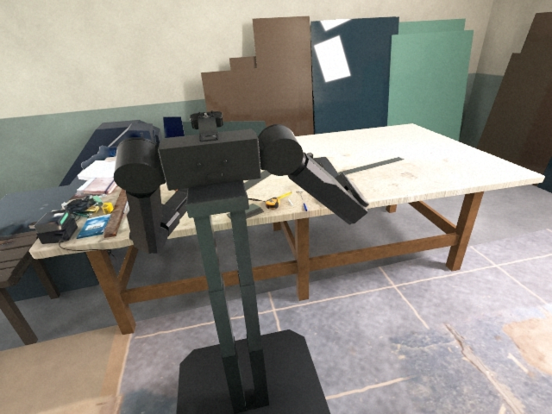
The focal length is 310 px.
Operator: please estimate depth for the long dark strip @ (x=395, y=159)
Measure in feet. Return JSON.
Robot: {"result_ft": 6.5}
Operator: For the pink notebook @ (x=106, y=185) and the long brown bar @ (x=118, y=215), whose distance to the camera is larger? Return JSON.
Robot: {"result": "pink notebook"}
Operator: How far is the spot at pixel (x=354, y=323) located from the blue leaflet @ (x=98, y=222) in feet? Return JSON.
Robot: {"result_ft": 5.0}
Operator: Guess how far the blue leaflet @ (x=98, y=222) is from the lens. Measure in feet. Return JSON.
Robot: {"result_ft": 4.8}
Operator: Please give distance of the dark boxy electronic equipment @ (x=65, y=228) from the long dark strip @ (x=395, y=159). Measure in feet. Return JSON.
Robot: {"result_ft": 6.1}
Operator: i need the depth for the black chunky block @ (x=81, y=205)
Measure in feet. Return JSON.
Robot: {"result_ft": 5.2}
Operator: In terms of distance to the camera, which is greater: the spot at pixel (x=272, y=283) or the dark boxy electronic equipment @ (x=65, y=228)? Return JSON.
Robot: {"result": "spot at pixel (x=272, y=283)"}
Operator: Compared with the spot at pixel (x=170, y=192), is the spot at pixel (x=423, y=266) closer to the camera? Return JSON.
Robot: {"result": false}
